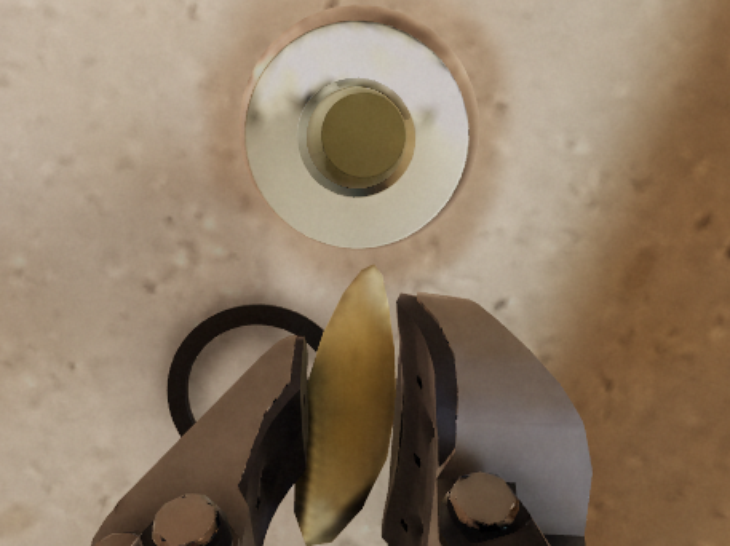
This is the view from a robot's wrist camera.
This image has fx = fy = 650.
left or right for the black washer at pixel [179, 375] left
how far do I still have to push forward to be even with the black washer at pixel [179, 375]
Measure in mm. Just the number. 26
